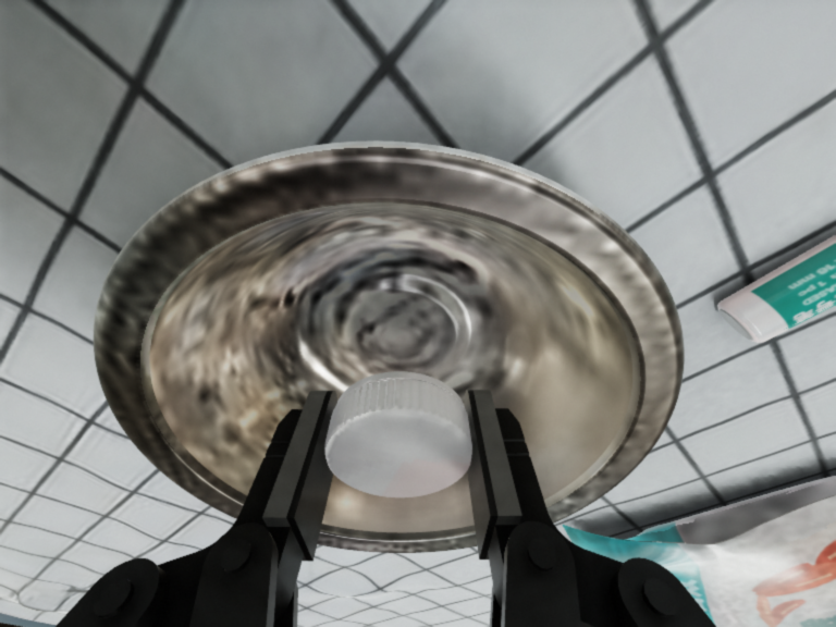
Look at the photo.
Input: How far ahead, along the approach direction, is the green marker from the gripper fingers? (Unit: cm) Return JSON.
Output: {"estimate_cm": 1.9}
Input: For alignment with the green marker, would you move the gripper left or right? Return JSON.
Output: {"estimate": "right"}
